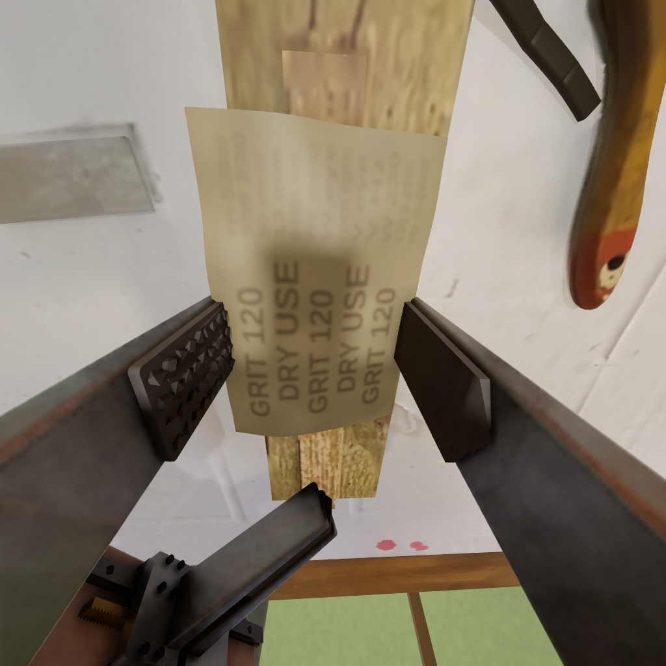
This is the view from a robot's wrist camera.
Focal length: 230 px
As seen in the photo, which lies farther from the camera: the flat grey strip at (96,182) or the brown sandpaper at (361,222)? the flat grey strip
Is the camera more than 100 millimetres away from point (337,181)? no
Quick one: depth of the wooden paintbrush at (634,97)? 87 millimetres
